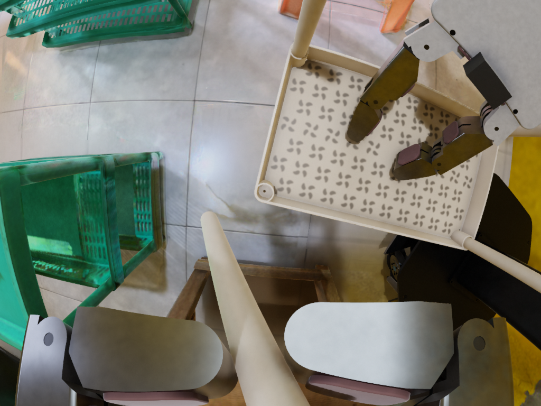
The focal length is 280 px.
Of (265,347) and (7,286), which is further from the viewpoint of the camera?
(7,286)

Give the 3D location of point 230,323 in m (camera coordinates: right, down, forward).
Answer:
(-0.015, 0.046, 0.097)

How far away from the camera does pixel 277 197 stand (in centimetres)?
33.4

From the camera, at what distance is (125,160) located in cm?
59.9

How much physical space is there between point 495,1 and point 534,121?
118mm

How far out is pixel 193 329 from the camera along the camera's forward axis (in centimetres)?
7.1

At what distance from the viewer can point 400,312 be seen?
0.072 m

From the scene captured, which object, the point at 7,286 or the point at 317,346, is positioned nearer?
the point at 317,346

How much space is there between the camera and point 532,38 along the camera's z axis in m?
0.120

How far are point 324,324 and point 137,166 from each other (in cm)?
88.5

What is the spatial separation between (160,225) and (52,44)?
805mm

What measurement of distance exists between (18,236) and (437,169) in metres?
0.549

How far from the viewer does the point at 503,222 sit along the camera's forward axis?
0.638 m

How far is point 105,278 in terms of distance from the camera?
586 millimetres

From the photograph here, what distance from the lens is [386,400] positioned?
0.206ft

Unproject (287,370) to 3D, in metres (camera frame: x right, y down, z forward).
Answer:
(0.005, 0.050, 0.073)

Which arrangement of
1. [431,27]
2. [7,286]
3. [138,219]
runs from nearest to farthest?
[431,27] → [7,286] → [138,219]
